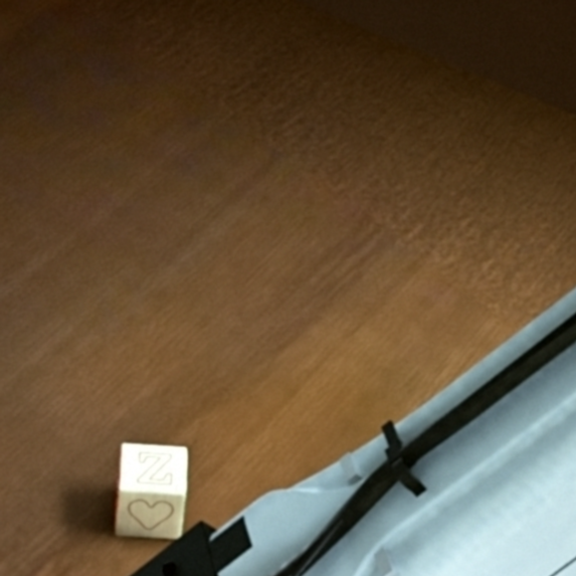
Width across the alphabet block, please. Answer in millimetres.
about 31 mm
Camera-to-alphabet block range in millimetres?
about 907 mm
